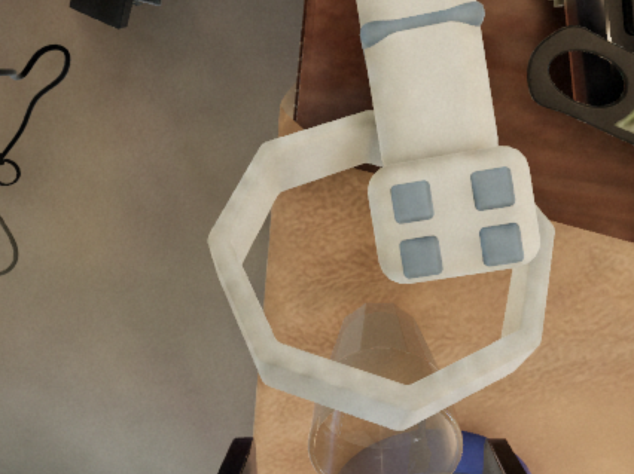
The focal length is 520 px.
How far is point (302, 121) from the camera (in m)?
0.19
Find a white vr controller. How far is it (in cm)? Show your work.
Pixel: (426, 43)
Edges: (211, 256), (523, 156)
Size in pixels = √((523 - 211)² + (256 - 156)²) = 328 px
Actual size ≈ 8.2 cm
Distance from the camera = focal length × actual size / size in pixels = 520 × 8.2 / 328 = 13.0 cm
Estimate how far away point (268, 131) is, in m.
0.97
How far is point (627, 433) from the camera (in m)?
0.25
